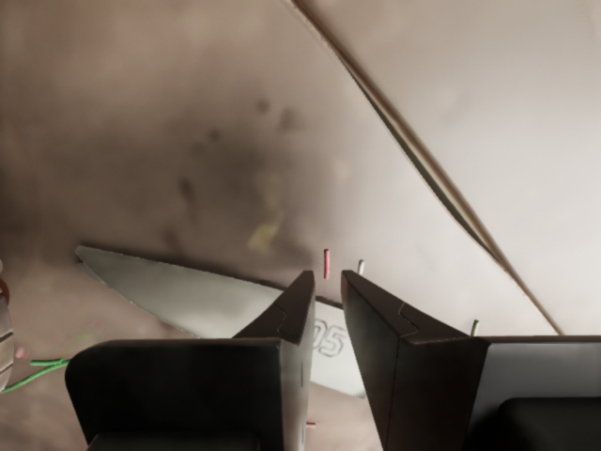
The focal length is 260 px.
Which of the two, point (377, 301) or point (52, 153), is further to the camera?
point (52, 153)

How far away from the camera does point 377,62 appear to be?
0.090 m

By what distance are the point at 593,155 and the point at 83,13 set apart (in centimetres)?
19.2

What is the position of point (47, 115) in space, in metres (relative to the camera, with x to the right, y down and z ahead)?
(-0.093, -0.041, 0.095)

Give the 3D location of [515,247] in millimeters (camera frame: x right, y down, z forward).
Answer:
(95, 10, 114)

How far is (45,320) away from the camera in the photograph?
0.123 m

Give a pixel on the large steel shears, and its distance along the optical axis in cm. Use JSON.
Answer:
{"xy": [218, 303], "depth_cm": 11.5}

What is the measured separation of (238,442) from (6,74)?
0.449 ft

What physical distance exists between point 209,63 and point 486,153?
0.357 ft

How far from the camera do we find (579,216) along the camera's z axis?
110mm

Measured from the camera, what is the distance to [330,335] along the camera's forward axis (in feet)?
0.394

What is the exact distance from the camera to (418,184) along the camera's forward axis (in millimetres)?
107

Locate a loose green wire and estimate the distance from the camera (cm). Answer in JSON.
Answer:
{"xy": [31, 378], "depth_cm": 13.0}

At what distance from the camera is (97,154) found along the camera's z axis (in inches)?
3.93

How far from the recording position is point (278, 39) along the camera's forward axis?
9.0 cm

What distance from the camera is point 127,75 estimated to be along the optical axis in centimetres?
9.2

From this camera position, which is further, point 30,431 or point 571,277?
point 30,431

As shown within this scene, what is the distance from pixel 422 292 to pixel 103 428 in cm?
12.3
